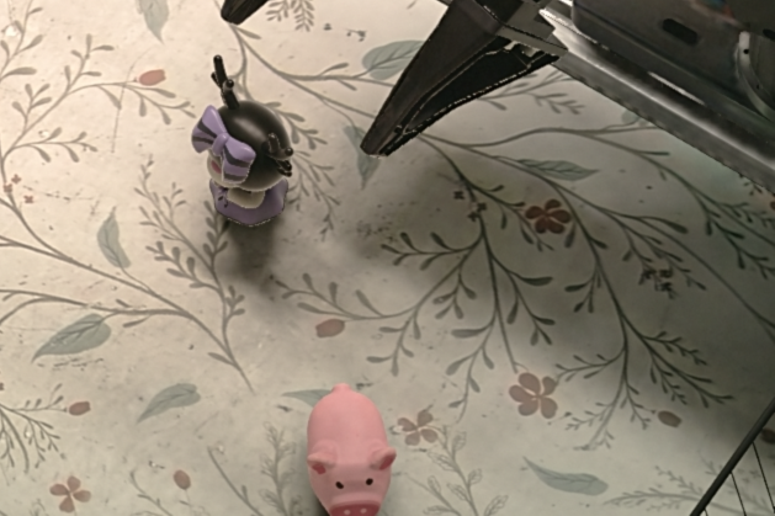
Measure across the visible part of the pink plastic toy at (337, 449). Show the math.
Physical span: about 3.4 cm
Edge pixels: (306, 449), (395, 449)
Span in pixels = 395 - 306 = 89 px
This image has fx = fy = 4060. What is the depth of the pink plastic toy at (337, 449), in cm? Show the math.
Distance from the camera = focal length * physical span / span in pixels = 4060 * 3.4 / 89 = 155.1 cm
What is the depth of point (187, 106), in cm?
160.4
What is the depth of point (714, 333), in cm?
153.8
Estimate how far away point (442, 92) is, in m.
1.487
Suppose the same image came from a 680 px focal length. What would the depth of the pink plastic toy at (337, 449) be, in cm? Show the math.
Distance from the camera = focal length * physical span / span in pixels = 680 * 3.4 / 89 = 26.0 cm
